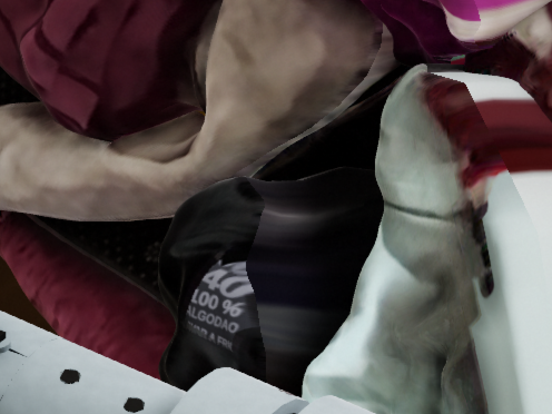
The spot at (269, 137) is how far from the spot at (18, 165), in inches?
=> They're about 4.7 inches apart.
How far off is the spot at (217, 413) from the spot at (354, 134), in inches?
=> About 19.7 inches.
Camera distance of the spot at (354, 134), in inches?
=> That's 45.3 inches.
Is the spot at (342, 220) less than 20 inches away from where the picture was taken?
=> nope
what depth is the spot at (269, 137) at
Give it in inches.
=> Its depth is about 44.4 inches.
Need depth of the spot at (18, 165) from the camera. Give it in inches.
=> 46.1 inches or so.
